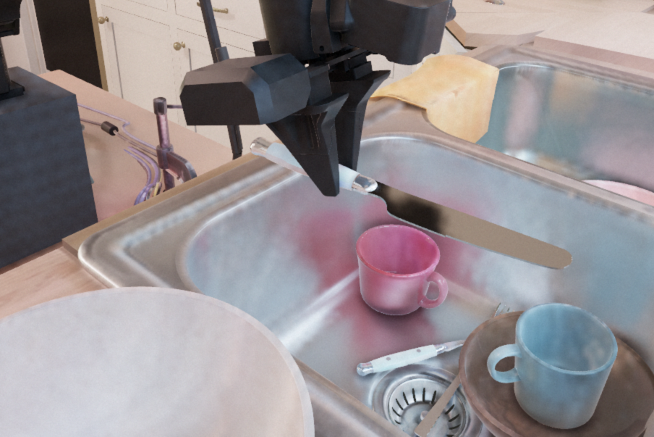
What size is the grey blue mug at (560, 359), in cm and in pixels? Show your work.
True size ≈ 11.6 cm
Endpoints: (522, 408), (594, 316)
Size in pixels = √((594 − 522)² + (408 − 316)²) = 117 px
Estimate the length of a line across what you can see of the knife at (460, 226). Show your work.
True size ≈ 14.4 cm
Endpoints: (339, 180), (567, 267)
Size in pixels = √((567 − 339)² + (267 − 180)²) = 244 px
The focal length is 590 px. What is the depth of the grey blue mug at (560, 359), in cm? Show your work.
Depth = focal length × true size ÷ size in pixels = 590 × 11.6 ÷ 117 = 58.5 cm
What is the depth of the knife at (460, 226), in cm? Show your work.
Depth = focal length × true size ÷ size in pixels = 590 × 14.4 ÷ 244 = 34.8 cm
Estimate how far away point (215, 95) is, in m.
0.29
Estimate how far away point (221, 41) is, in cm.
181.8
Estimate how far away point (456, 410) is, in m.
0.62
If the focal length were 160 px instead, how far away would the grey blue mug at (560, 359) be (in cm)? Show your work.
Depth = focal length × true size ÷ size in pixels = 160 × 11.6 ÷ 117 = 15.9 cm
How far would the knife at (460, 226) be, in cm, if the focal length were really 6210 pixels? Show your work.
Depth = focal length × true size ÷ size in pixels = 6210 × 14.4 ÷ 244 = 366.5 cm
